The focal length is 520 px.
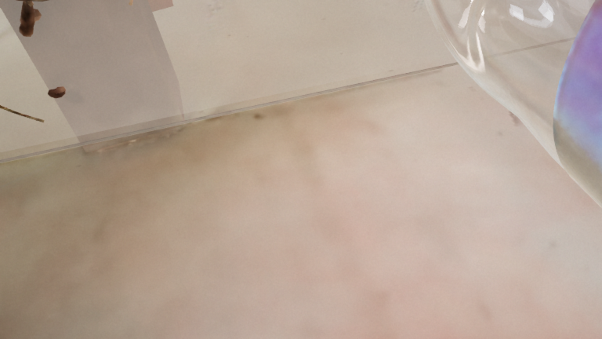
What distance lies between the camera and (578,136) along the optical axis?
119 mm

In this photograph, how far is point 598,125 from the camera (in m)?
0.111

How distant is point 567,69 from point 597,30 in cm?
1.1

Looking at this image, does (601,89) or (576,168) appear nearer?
(601,89)

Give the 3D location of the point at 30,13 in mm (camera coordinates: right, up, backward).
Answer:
(-91, 52, -176)

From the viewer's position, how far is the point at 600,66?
107mm

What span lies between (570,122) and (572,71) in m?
0.012

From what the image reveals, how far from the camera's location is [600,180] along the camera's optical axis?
118 mm

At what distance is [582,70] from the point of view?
0.367 ft

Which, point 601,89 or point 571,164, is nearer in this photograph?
point 601,89

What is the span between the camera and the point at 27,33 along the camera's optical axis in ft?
0.591

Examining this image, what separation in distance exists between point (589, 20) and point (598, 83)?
0.53 inches

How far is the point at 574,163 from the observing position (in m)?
0.127

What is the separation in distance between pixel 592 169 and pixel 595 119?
0.046 feet

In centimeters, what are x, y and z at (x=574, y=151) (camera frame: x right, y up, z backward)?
(6.4, 0.4, -12.3)

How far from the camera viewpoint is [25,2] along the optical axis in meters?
0.174

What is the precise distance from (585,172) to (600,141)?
0.014 meters

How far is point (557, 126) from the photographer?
126mm

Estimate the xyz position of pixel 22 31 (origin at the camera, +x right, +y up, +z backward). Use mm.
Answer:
(-95, 47, -180)
